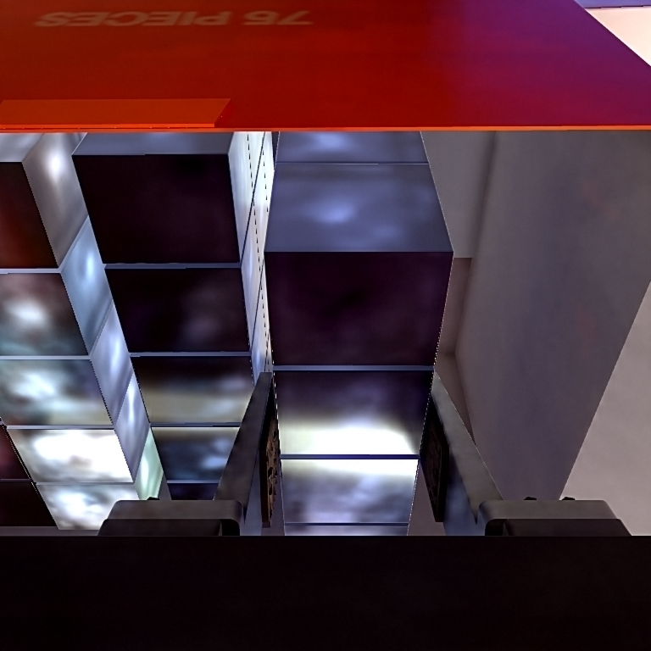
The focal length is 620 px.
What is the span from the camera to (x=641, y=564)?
10.7cm

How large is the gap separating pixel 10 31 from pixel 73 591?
0.16 metres

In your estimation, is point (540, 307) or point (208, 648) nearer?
point (208, 648)

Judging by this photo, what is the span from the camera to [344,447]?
186mm

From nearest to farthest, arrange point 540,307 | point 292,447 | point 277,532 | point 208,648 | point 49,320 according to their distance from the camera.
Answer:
1. point 208,648
2. point 292,447
3. point 49,320
4. point 540,307
5. point 277,532

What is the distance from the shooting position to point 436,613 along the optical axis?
97 mm

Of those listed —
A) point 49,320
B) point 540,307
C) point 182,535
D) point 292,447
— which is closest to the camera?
point 182,535

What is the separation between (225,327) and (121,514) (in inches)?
3.70

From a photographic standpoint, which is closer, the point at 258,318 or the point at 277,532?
the point at 258,318

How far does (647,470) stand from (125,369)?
19.4cm

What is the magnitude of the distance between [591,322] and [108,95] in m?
0.15

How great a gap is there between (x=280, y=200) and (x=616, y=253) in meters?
0.10

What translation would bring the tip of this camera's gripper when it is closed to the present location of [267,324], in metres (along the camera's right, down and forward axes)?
(-0.033, -0.028, 0.074)

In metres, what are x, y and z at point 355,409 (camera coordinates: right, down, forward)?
(0.008, 0.024, 0.175)

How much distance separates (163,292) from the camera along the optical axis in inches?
7.91

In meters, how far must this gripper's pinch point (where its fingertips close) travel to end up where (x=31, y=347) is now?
0.11

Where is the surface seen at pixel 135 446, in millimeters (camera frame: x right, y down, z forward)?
(-83, 53, 271)

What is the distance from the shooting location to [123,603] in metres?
0.10

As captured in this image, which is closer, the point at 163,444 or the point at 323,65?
the point at 323,65

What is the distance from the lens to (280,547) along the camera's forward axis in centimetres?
11.1

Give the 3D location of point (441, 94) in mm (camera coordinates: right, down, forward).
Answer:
(27, -54, 145)

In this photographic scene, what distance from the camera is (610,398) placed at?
0.18 metres

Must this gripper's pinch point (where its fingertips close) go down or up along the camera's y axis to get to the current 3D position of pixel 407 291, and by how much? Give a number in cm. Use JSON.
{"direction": "up", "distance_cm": 3.5}

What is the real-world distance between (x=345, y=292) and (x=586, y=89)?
0.245 ft

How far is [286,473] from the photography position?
194mm

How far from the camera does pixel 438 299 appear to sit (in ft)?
0.49

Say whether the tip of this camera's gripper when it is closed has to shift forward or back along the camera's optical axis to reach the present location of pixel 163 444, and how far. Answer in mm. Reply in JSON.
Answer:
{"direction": "forward", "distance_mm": 47}
